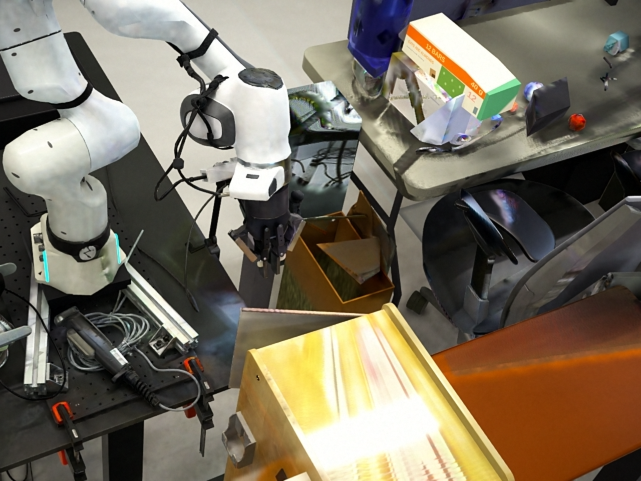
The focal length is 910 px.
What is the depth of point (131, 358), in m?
1.808
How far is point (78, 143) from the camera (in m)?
1.579
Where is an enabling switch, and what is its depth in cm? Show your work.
Pixel: (108, 356)
Edge pixels: (62, 312), (155, 407)
Size in pixels = sqrt((155 - 62)^2 + (407 - 312)^2) = 133 px
True size ≈ 25.8 cm
Depth = focal length * true size / size in pixels = 910 * 25.8 / 133 = 176.5 cm
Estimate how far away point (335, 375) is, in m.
1.506
